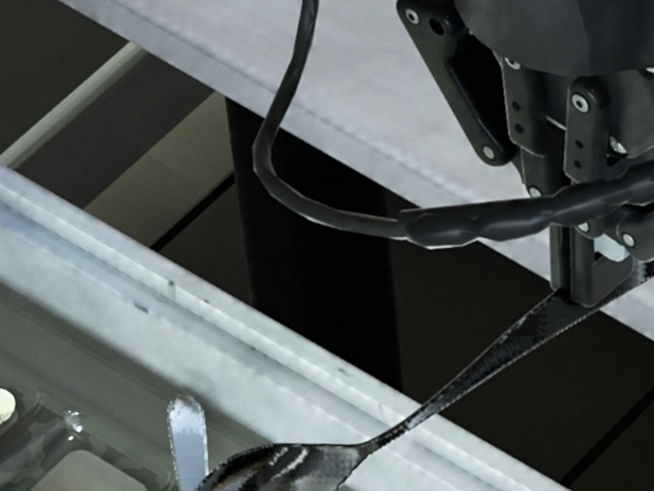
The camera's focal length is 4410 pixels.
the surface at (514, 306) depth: 2.58 m.
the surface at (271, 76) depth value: 1.72 m.
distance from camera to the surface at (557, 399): 2.53 m.
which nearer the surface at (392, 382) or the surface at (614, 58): The surface at (614, 58).
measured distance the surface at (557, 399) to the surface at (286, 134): 0.61 m.
